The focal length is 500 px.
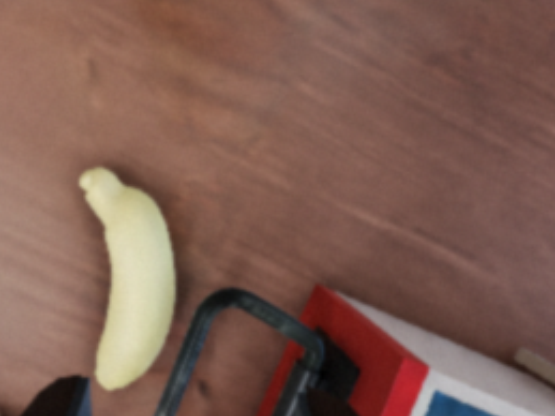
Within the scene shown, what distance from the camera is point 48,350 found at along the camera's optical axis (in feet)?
0.760

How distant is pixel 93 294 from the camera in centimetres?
23.4

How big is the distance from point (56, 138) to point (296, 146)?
0.386ft

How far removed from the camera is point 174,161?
0.773ft

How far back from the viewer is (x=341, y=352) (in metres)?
0.215

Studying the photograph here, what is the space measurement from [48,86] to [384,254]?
0.187 metres

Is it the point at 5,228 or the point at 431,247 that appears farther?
the point at 431,247

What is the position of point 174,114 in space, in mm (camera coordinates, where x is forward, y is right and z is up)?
(232, -53, 47)

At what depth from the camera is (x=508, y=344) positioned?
0.298 m

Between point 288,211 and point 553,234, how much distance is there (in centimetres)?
14.3

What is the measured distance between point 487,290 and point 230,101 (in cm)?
16.7

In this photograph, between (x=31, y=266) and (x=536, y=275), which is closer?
(x=31, y=266)

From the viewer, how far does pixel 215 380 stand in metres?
0.257

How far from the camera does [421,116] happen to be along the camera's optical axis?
0.877 ft

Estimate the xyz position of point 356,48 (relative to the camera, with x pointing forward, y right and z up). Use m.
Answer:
(0.253, 0.036, 0.083)

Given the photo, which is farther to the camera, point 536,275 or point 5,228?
point 536,275

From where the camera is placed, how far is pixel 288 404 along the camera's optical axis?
21.7cm
